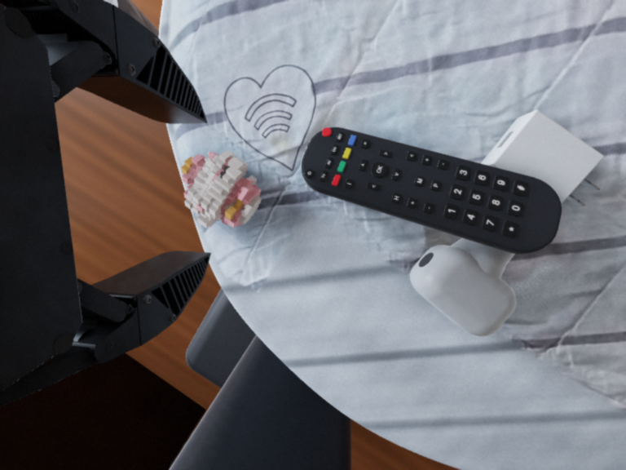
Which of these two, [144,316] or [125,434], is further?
[125,434]

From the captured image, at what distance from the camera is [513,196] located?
0.157 m

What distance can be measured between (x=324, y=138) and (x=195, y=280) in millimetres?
117

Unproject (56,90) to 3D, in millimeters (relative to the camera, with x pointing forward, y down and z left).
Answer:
(76, -39, 69)

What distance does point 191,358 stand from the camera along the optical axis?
764 millimetres

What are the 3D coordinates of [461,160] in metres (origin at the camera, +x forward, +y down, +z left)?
(0.167, -0.044, -0.088)

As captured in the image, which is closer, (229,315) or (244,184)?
(244,184)

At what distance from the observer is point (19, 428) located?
2.449 feet

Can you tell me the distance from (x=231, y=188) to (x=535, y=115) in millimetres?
188

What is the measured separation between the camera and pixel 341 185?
0.172 metres

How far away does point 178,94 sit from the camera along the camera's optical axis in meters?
0.132

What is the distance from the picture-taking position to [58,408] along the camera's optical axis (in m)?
0.829

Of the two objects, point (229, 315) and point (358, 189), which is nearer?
point (358, 189)

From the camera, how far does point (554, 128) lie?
160 millimetres

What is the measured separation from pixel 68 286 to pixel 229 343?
0.739 m

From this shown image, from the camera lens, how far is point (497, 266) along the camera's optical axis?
0.167 metres

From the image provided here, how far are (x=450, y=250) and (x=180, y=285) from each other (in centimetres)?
15.3
